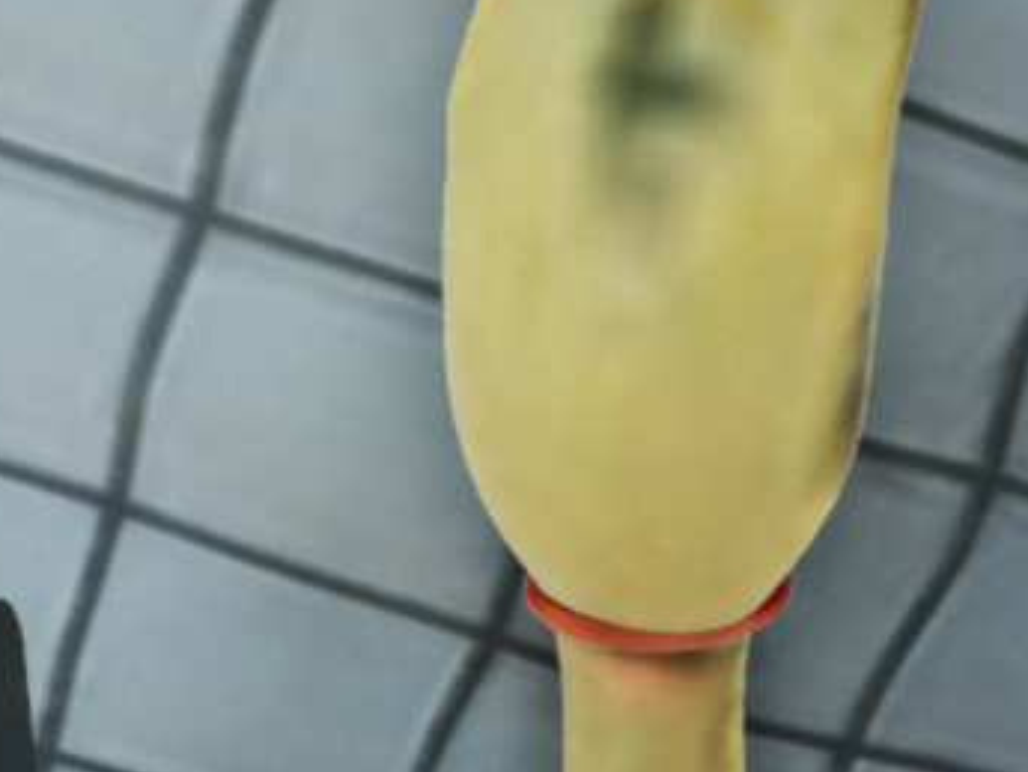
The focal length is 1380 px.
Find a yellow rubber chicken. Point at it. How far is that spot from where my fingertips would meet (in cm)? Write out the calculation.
Where the fingertips would meet: at (667, 730), depth ≈ 8.1 cm
Yellow rubber chicken: at (648, 70), depth ≈ 11.5 cm
Ahead = object depth - fingertip depth = 11.5 - 8.1 = 3.4 cm
Right of the fingertips ≈ 0.3 cm
Down from the fingertips ≈ -4.6 cm
Straight-line distance = √(ahead² + right² + down²) = √(3.4² + 0.3² + (-4.6)²) = 5.7 cm
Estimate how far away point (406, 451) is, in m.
0.158
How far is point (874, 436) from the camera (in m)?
0.159
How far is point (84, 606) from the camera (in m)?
0.167
